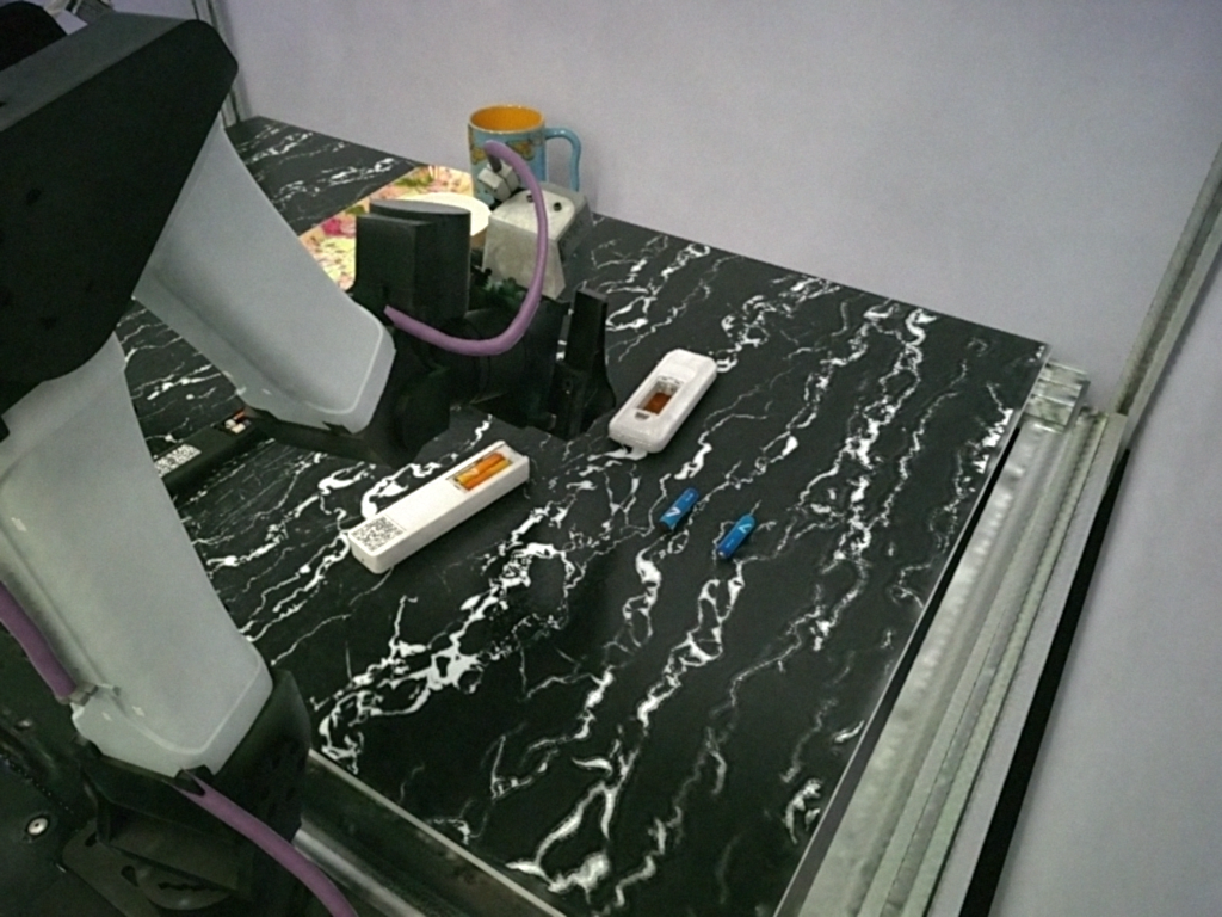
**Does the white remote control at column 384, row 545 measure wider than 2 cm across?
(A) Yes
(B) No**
(A) Yes

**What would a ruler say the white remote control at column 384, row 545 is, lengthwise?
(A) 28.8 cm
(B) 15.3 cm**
(B) 15.3 cm

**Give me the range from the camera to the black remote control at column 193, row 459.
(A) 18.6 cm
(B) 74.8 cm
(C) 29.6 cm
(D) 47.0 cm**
(B) 74.8 cm

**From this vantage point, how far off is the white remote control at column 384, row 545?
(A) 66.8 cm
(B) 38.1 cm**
(A) 66.8 cm

